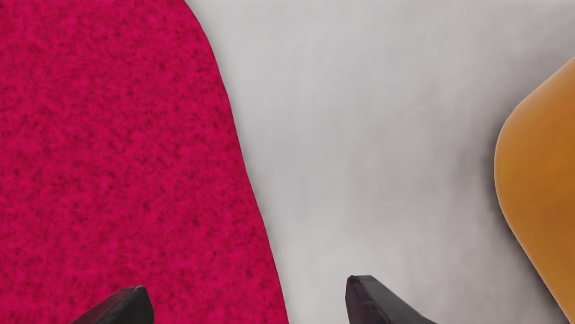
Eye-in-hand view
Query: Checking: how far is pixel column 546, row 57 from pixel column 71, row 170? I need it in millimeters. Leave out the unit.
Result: 330
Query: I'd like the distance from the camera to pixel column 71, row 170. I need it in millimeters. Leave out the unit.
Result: 315
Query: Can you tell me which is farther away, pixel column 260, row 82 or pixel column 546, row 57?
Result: pixel column 546, row 57
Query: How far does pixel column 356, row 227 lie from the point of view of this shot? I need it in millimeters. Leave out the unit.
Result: 366
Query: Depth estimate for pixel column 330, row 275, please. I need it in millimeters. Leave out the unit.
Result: 355
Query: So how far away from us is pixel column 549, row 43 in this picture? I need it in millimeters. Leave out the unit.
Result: 440
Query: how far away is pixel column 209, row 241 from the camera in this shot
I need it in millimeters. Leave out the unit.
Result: 323
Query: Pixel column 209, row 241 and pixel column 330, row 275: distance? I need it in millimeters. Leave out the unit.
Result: 77
